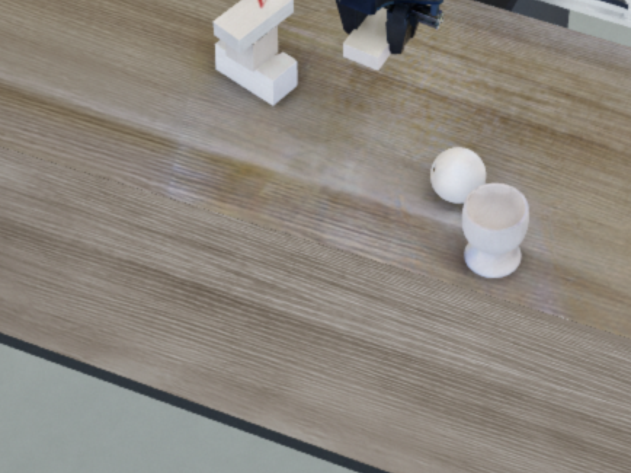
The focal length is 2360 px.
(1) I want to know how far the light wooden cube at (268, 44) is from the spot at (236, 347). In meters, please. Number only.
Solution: 0.37
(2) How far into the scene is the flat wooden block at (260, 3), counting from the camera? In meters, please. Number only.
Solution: 1.82
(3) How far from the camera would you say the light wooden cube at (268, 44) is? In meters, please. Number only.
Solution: 1.83
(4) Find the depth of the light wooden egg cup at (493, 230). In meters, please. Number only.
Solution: 1.70
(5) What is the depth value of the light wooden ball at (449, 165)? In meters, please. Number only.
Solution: 1.76
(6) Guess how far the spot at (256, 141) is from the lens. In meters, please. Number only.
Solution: 1.83
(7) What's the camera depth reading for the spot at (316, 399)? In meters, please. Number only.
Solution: 1.51
